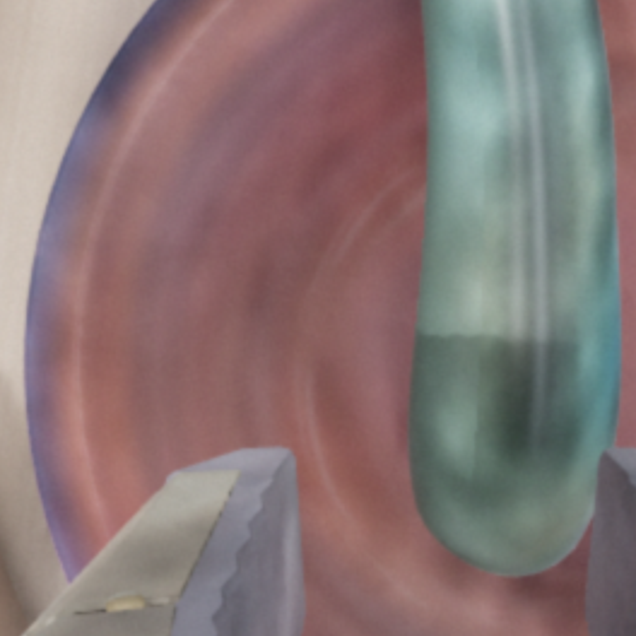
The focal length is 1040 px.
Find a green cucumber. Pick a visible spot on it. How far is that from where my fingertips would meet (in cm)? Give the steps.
Where the fingertips would meet: at (445, 523), depth ≈ 13.3 cm
Green cucumber: at (523, 22), depth ≈ 13.8 cm
Forward = object depth − fingertip depth = 13.8 − 13.3 = 0.5 cm
Right of the fingertips ≈ 1.1 cm
Down from the fingertips ≈ -6.6 cm
Straight-line distance = √(forward² + right² + down²) = √(0.5² + 1.1² + (-6.6)²) = 6.7 cm
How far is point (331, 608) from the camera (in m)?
0.189
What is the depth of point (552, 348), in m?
0.155
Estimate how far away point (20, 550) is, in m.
0.216
